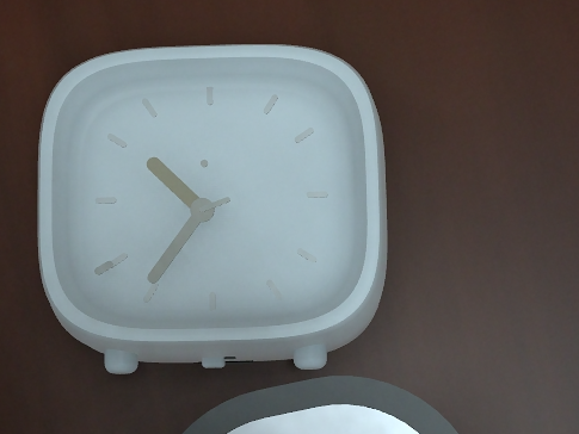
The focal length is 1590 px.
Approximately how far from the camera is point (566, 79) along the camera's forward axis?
0.455 metres

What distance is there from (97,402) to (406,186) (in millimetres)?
106

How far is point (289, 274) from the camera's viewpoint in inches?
16.38

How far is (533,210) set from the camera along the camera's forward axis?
1.472ft

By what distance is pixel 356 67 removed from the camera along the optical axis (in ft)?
1.503

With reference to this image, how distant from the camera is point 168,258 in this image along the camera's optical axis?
0.415 meters

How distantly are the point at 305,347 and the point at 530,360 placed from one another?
0.224ft

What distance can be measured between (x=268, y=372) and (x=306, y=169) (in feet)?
0.200

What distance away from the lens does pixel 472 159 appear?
452 millimetres

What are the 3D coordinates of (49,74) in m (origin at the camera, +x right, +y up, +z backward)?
(-0.070, 0.041, -0.461)

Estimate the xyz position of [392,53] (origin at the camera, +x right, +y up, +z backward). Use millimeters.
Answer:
(30, 47, -458)

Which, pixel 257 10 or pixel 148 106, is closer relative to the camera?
pixel 148 106

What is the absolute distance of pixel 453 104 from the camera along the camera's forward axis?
455mm

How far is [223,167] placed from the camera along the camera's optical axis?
1.384ft

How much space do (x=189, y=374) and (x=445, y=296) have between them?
0.075 m

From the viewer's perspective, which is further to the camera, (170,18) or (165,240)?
(170,18)

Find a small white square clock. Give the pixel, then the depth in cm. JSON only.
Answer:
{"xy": [284, 245], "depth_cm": 41.7}
